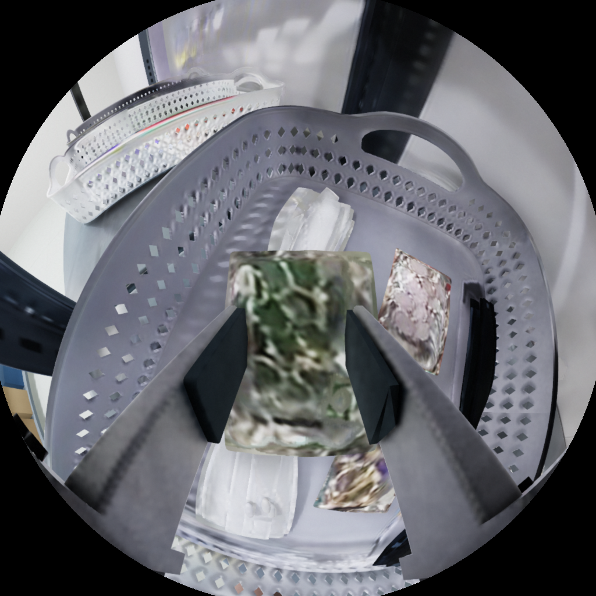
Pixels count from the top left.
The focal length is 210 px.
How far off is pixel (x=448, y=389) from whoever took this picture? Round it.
Estimated at 12 centimetres.

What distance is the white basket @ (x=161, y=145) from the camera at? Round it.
It's 15 centimetres away.

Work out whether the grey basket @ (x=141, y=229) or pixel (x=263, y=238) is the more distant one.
Pixel (x=263, y=238) is further away.

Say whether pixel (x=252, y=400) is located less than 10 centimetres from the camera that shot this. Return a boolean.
true

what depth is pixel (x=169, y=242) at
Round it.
Estimated at 10 centimetres.

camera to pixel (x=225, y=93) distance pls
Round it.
About 27 centimetres from the camera.

